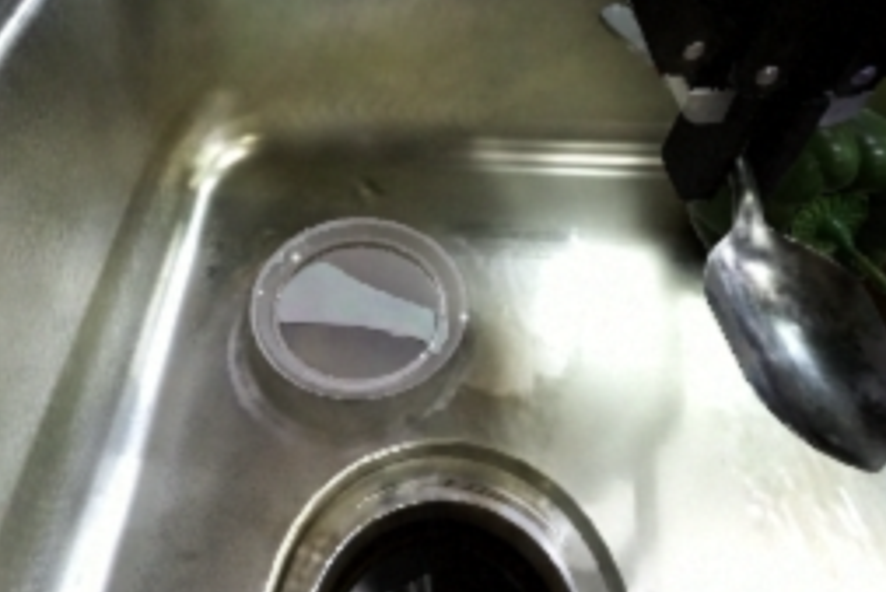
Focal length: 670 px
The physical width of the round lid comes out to 88 mm.
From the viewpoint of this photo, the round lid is 263 mm away.
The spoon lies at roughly 159 mm from the camera.
